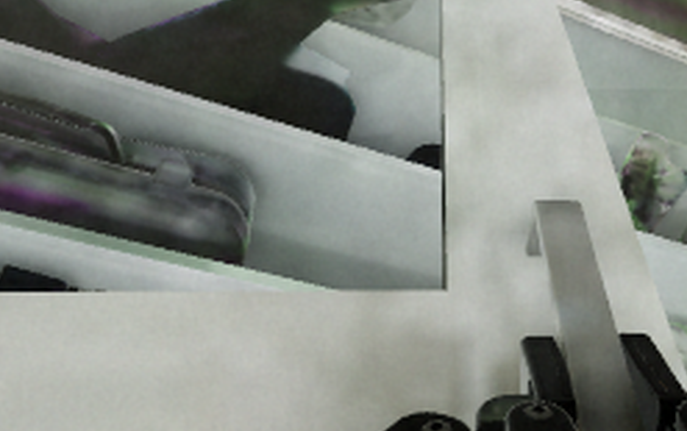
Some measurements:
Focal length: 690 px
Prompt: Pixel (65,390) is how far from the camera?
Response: Approx. 7.3 inches.

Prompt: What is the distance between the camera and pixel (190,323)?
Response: Approx. 7.9 inches.

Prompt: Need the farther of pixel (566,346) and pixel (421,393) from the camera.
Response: Pixel (421,393).

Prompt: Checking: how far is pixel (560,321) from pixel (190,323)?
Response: Approx. 4.0 inches.

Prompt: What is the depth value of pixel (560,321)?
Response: Approx. 6.1 inches.

